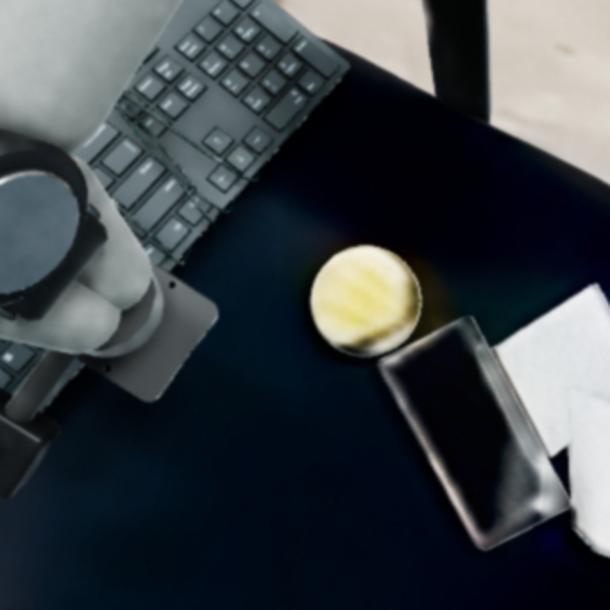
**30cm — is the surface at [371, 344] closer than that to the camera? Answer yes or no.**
No.

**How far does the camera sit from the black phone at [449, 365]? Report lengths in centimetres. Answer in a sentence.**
From the viewpoint of this photo, the black phone at [449, 365] is 55.1cm away.

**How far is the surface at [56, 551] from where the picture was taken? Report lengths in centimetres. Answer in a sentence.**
The camera is separated from the surface at [56, 551] by 53.2cm.

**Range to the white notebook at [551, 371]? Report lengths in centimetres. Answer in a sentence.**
The white notebook at [551, 371] appears at a camera distance of 56.6cm.

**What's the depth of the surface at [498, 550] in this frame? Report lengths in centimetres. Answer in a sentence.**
From the viewpoint of this photo, the surface at [498, 550] is 55.7cm away.

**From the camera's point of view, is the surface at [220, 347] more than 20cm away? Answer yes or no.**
Yes.

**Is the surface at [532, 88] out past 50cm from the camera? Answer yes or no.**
Yes.

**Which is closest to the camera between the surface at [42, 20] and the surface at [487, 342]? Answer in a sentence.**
Out of the surface at [42, 20] and the surface at [487, 342], closest to the camera is the surface at [42, 20].

